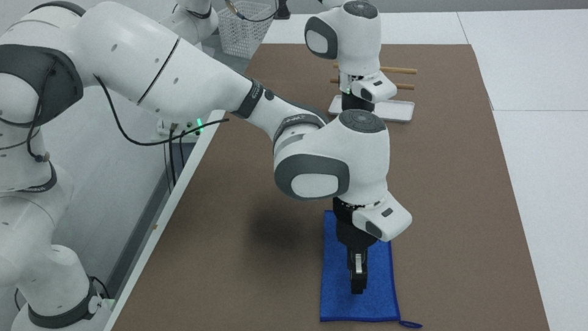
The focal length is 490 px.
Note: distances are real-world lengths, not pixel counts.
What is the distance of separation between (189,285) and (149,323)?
107 millimetres

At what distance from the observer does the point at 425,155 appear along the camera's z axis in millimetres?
1292

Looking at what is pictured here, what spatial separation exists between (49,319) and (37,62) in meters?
0.558

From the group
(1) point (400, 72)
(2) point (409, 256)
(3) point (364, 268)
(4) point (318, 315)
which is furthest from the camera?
(1) point (400, 72)

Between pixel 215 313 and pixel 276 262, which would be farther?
pixel 276 262

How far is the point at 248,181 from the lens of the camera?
125.7 centimetres

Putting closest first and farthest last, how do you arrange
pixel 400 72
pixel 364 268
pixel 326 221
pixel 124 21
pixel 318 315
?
1. pixel 124 21
2. pixel 364 268
3. pixel 318 315
4. pixel 326 221
5. pixel 400 72

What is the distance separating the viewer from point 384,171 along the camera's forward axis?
746mm

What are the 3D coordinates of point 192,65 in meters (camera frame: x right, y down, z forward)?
(-0.132, -0.129, 0.639)

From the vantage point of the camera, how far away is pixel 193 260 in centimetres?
105.7

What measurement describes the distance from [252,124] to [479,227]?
0.709 m

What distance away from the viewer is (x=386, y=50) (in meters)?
1.807

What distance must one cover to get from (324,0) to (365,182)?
58.2cm

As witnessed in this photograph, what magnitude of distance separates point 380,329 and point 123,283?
139.8 cm

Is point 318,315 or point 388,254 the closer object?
point 318,315

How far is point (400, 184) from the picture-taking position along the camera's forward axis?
1209mm

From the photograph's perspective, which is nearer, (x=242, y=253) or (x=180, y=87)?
(x=180, y=87)

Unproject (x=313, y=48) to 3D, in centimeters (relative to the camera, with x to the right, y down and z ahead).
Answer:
(4.3, -25.1, 106.1)

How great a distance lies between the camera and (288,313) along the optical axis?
3.063ft

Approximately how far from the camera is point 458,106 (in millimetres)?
1470

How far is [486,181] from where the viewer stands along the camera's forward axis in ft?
3.926

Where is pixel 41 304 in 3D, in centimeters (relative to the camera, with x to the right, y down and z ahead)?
(-46.0, 25.3, 89.5)

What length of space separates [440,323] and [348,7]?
0.625 meters
